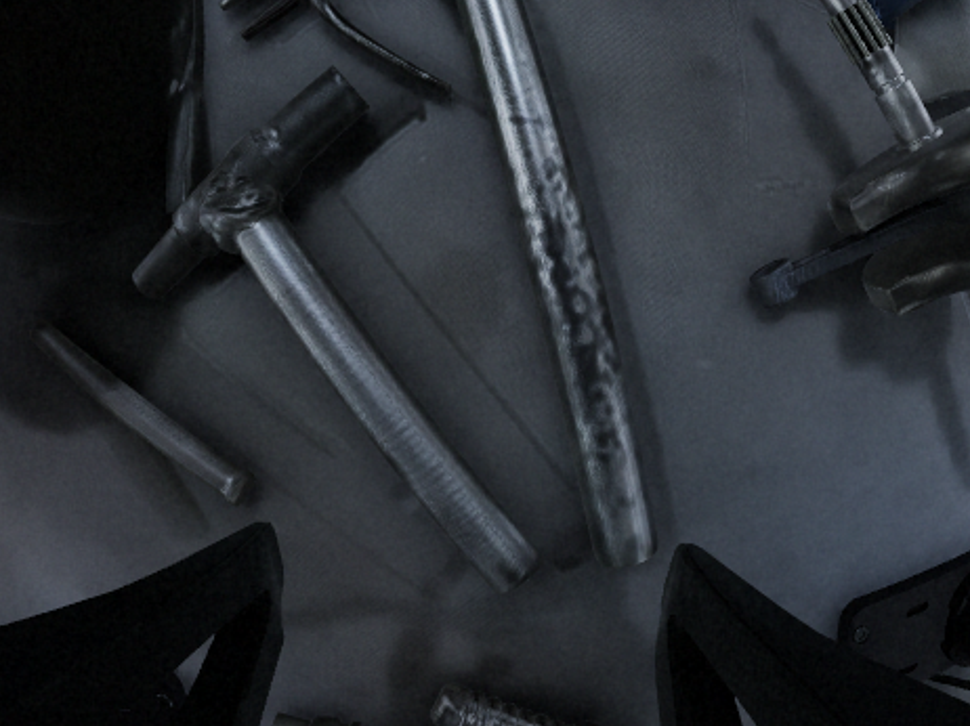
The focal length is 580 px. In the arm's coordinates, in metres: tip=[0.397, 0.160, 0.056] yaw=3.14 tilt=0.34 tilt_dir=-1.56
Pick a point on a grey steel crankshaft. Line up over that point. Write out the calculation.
Grey steel crankshaft: at (937, 187)
Where the gripper would land: (486, 420)
Offset right in the image ~ 0.149 m
Offset up in the image ~ 0.089 m
Image right, in the arm's axes = (cos(yaw), sin(yaw)) = (cos(3.14), sin(3.14)) = (-1.000, 0.002)
Image up, in the arm's axes = (-sin(yaw), cos(yaw)) = (-0.002, -1.000)
Move = offset right * image right + offset up * image up = 0.149 * (-1.000, 0.002) + 0.089 * (-0.002, -1.000) = (-0.149, -0.089) m
Target = tip + move = (0.397, 0.160) + (-0.149, -0.089) = (0.248, 0.071) m
Length of the move = sqrt((-0.149)**2 + (-0.089)**2) = 0.174 m
Lined up already (within 0.02 m)? 0.174 >= 0.02, so no
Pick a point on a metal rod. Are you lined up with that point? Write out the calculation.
Metal rod: at (162, 441)
Where the gripper would land: (486, 420)
Offset right in the image ~ -0.135 m
Offset up in the image ~ -0.017 m
Image right, in the arm's axes = (cos(yaw), sin(yaw)) = (cos(3.14), sin(3.14)) = (-1.000, 0.002)
Image up, in the arm's axes = (-sin(yaw), cos(yaw)) = (-0.002, -1.000)
Move = offset right * image right + offset up * image up = -0.135 * (-1.000, 0.002) + (-0.017) * (-0.002, -1.000) = (0.135, 0.017) m
Target = tip + move = (0.397, 0.160) + (0.135, 0.017) = (0.532, 0.177) m
Length of the move = sqrt(0.135**2 + 0.017**2) = 0.136 m
Lined up (within 0.02 m)? 0.136 >= 0.02, so no
